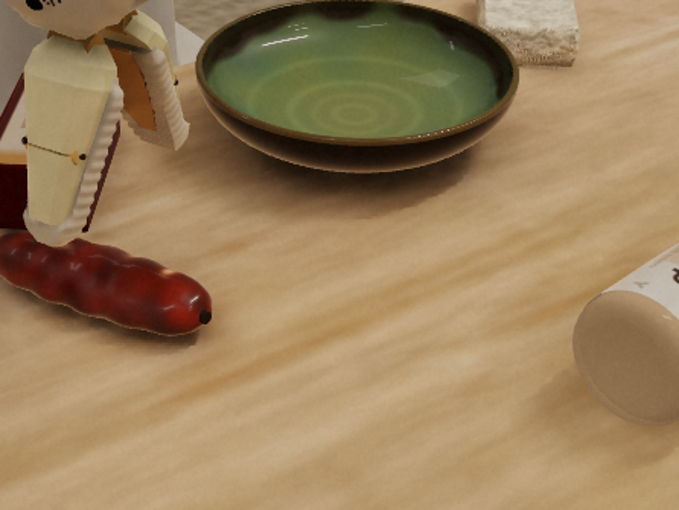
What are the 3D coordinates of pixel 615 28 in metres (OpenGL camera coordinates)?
(0.204, 0.168, -1.045)

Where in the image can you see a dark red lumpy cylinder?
[49, 277]

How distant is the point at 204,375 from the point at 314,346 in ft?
0.195

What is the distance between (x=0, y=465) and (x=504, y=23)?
511mm

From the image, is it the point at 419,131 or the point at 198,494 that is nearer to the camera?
the point at 198,494

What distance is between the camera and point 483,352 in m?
0.708

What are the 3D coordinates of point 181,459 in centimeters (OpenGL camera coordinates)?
(-7.2, -9.3, -63.2)

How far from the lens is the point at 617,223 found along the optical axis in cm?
81.6

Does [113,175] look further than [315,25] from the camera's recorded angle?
No

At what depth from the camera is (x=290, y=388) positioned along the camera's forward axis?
67.7 cm

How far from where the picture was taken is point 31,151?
0.651m

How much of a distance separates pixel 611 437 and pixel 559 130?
0.987ft

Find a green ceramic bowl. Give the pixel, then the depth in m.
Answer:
(302, 73), 0.927 m

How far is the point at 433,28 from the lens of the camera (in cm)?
94.4

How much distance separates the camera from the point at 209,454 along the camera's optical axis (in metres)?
0.635

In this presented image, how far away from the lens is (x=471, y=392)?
68.1 centimetres

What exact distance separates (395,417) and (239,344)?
0.093 meters

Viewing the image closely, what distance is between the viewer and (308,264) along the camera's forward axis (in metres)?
0.768

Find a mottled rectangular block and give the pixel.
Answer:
[547, 38]

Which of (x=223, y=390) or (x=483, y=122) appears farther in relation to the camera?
(x=483, y=122)
